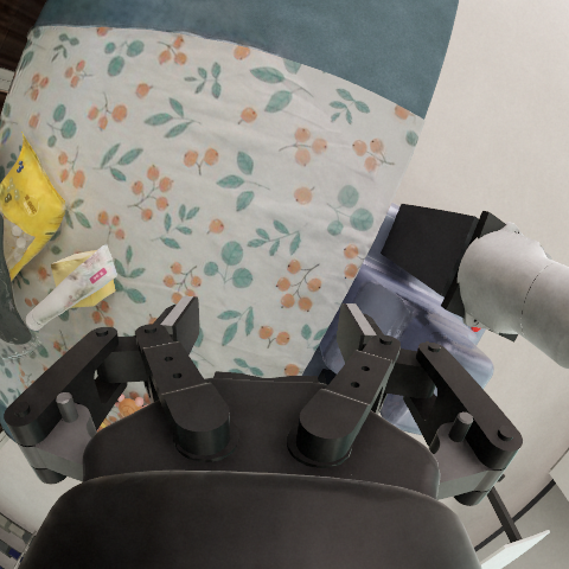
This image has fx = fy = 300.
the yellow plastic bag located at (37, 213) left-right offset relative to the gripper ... Left: 369mm
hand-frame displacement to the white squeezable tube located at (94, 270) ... Left: 232mm, down: 29mm, forward: 194mm
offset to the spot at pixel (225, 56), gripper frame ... Left: 64mm, up: 261mm, forward: 272mm
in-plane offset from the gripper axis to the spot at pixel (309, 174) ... Right: 50mm, up: 85mm
